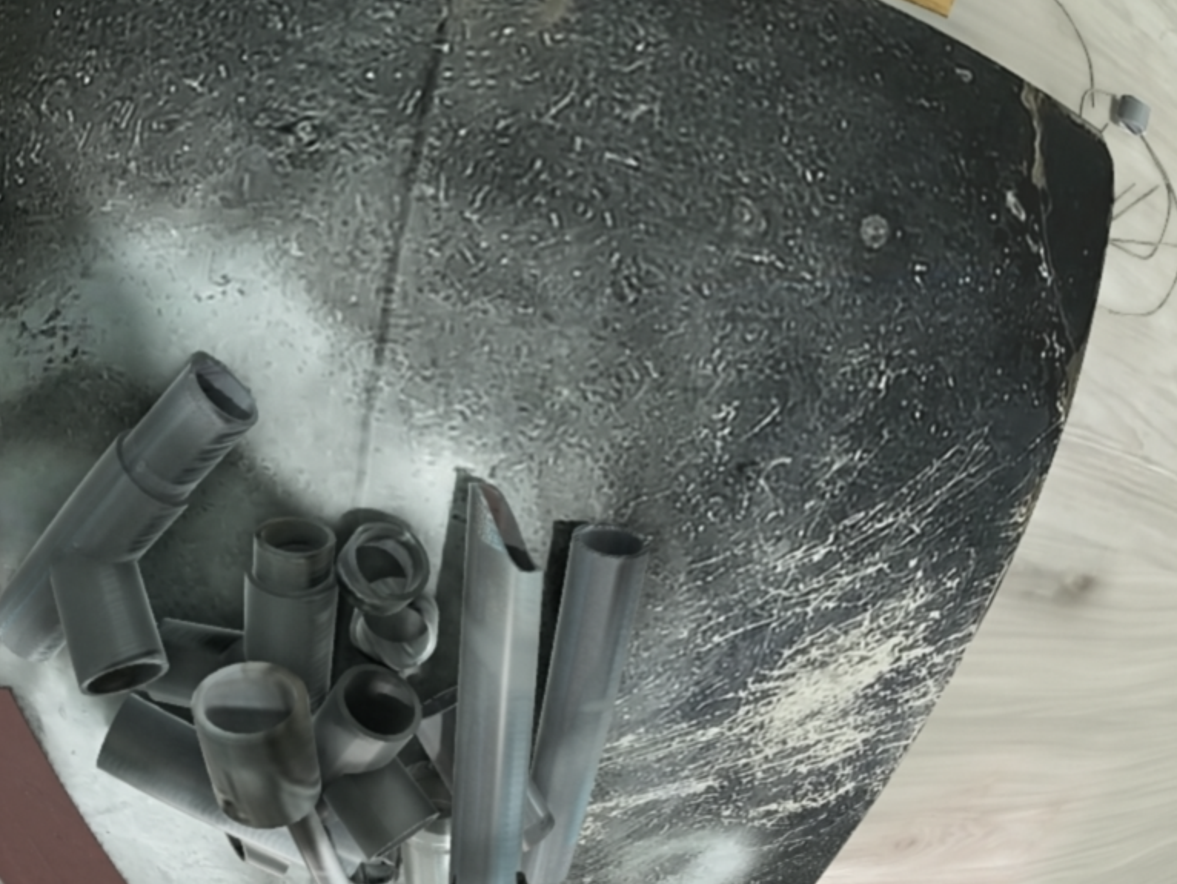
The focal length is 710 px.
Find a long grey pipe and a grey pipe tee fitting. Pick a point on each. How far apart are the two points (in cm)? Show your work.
Long grey pipe: at (492, 878), depth ≈ 17.9 cm
Grey pipe tee fitting: at (94, 560), depth ≈ 17.8 cm
Offset in the image plane ≈ 14.3 cm
Depth offset = 17.9 − 17.8 = 0.1 cm
Straight-line distance = √(offset in the image plane² + depth offset²) = √(14.3² + 0.1²) = 14.3 cm
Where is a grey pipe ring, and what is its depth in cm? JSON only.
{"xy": [403, 651], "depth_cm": 21.4}
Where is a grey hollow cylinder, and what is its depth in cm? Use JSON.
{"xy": [255, 783], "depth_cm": 16.6}
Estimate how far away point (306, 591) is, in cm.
18.5
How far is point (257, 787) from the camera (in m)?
0.167
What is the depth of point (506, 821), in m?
0.180
